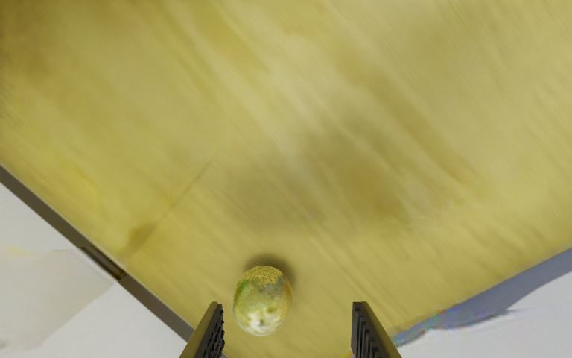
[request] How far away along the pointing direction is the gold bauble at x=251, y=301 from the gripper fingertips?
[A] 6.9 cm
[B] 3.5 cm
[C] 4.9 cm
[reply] [C]
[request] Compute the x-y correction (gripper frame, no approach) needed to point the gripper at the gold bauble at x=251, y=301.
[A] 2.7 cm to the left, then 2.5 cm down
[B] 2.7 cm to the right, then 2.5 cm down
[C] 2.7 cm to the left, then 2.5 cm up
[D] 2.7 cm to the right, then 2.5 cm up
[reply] [A]
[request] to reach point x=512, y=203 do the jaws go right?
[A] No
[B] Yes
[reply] [B]
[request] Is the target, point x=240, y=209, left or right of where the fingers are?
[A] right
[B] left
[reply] [B]
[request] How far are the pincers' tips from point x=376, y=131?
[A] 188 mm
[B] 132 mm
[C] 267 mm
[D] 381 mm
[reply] [B]
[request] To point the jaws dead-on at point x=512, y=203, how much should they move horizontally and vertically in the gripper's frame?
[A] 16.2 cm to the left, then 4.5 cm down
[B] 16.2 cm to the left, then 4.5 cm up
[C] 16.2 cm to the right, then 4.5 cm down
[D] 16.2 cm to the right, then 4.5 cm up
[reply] [D]
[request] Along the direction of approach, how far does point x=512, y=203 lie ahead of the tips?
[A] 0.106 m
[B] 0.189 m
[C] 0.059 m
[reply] [C]
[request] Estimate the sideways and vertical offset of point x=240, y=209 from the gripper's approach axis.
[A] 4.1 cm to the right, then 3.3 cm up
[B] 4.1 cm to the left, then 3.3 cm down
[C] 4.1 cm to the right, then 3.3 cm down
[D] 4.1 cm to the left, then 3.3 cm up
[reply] [D]
